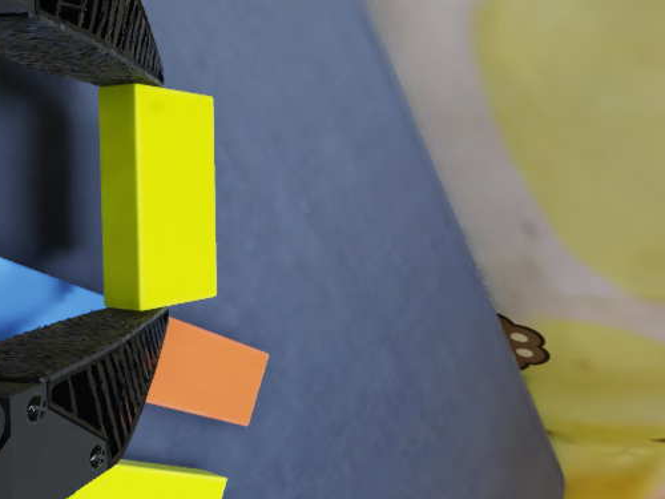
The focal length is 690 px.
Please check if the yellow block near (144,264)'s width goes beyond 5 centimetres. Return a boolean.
false
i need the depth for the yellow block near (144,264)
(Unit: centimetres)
17.6 centimetres
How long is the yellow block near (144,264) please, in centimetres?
5.7 centimetres
